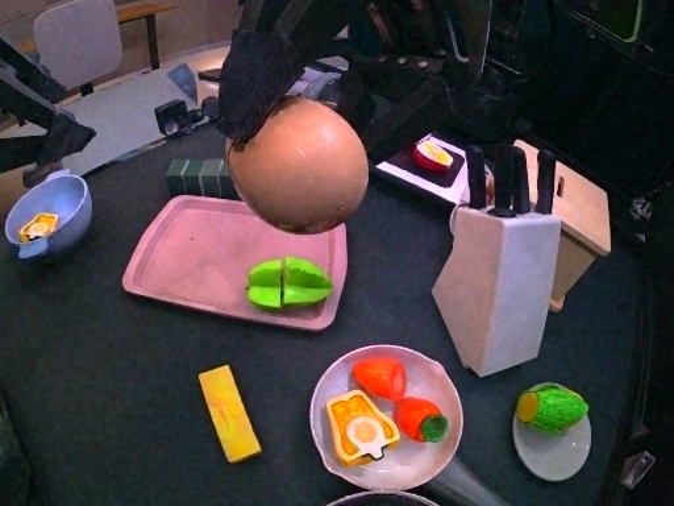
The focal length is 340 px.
1. Depth-wise, which is further back, the toy half apple at (x=427, y=152) or the toy corn at (x=565, y=402)?
the toy half apple
2. What's the camera's distance to the green block at (x=192, y=173)? No need to be exact.
~38 cm
3. does the knife block at (x=489, y=251) exceed 17 cm in distance from the camera
(Y/N)
Y
4. Using depth, how far is the bowl at (x=55, y=248) from the green block at (x=192, y=173)? No need to be exact.
~19 cm
5. Looking at this photo, what's the depth of the bowl at (x=55, y=248)? No need to be exact.
~28 cm
